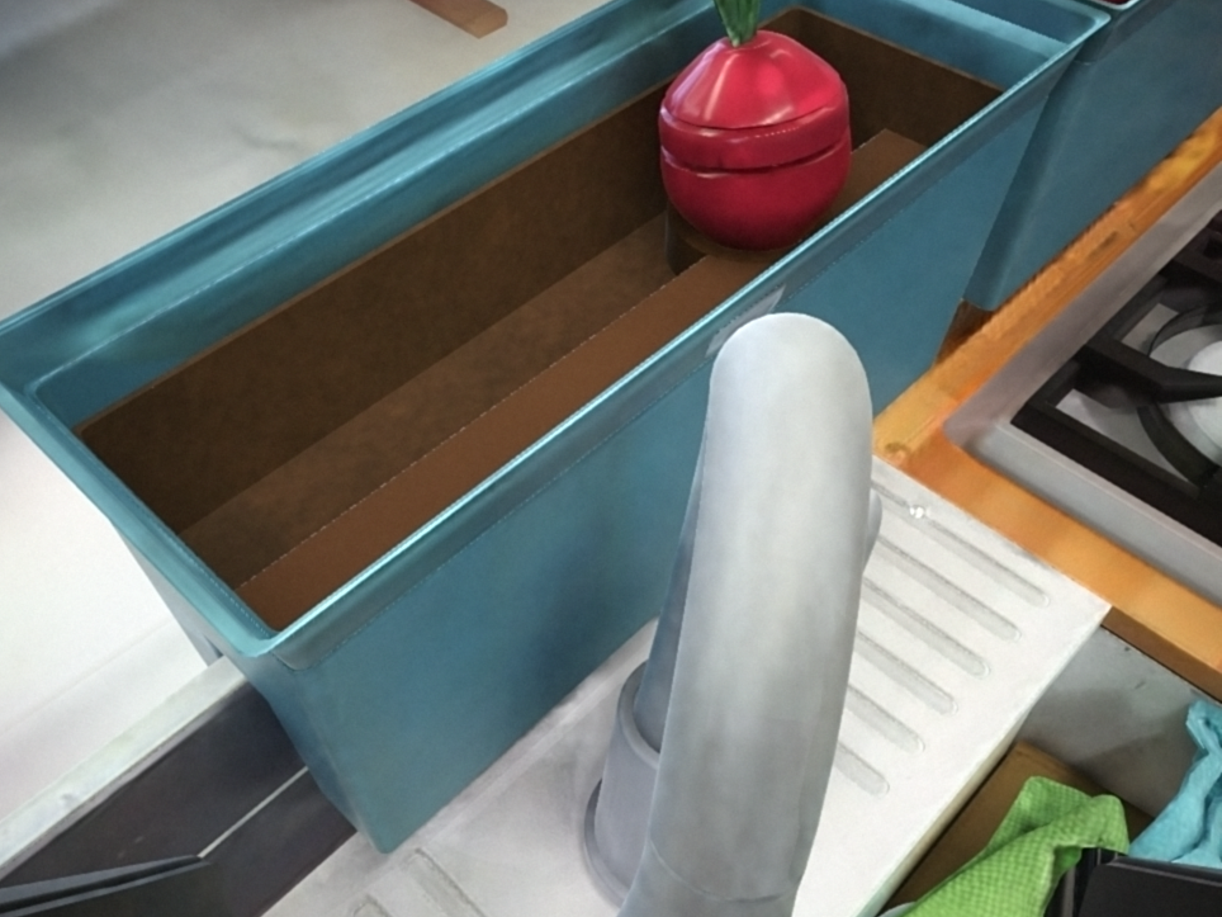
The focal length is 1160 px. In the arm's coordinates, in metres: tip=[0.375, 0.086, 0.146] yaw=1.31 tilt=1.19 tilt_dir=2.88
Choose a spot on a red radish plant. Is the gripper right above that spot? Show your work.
Red radish plant: pixel (766, 174)
Going straight down, the gripper lands: below the image
Error right in the image ≈ 0.040 m
Error up in the image ≈ 0.209 m
Image right, in the arm's axes = (cos(yaw), sin(yaw)) = (cos(1.31), sin(1.31)) = (0.258, 0.966)
Image up, in the arm's axes = (-sin(yaw), cos(yaw)) = (-0.966, 0.258)
Move = error right · image right + error up · image up = 0.040 · (0.258, 0.966) + 0.209 · (-0.966, 0.258) = (-0.192, 0.093) m
New position = tip + move = (0.375, 0.086) + (-0.192, 0.093) = (0.183, 0.179) m
Distance to move = √((-0.192)² + 0.093²) = 0.213 m
Lined up (within 0.02 m)? 0.213 ≥ 0.02, so no
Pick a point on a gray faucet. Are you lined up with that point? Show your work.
Gray faucet: pixel (787, 582)
Going straight down, the gripper lands: below the image
Error right in the image ≈ 0.017 m
Error up in the image ≈ 0.042 m
Image right, in the arm's axes = (cos(yaw), sin(yaw)) = (cos(1.31), sin(1.31)) = (0.258, 0.966)
Image up, in the arm's axes = (-sin(yaw), cos(yaw)) = (-0.966, 0.258)
Move = error right · image right + error up · image up = 0.017 · (0.258, 0.966) + 0.042 · (-0.966, 0.258) = (-0.036, 0.027) m
New position = tip + move = (0.375, 0.086) + (-0.036, 0.027) = (0.339, 0.113) m
Distance to move = √((-0.036)² + 0.027²) = 0.045 m
Lined up (within 0.02 m)? 0.045 ≥ 0.02, so no
